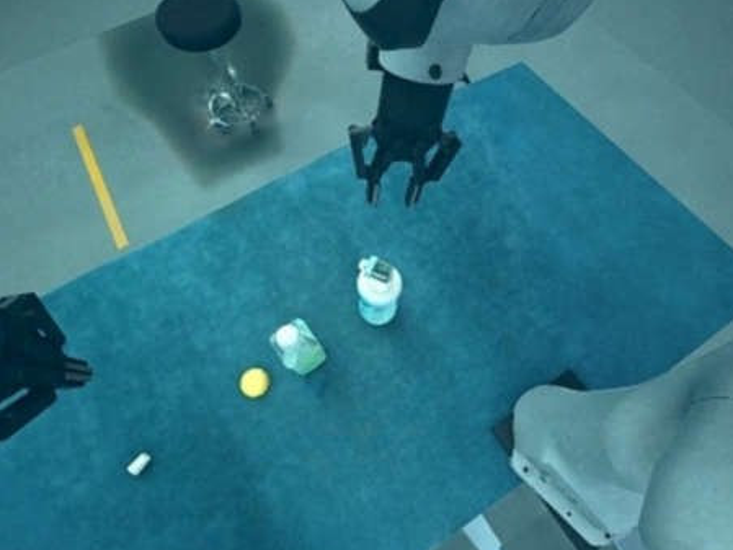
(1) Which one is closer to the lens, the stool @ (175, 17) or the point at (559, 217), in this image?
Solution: The point at (559, 217)
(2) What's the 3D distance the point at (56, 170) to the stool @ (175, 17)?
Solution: ~40.0 inches
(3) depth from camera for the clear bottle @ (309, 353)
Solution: ~19.6 inches
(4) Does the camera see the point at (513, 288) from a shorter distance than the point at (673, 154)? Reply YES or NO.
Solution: YES
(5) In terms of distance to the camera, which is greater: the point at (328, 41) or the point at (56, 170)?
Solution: The point at (328, 41)
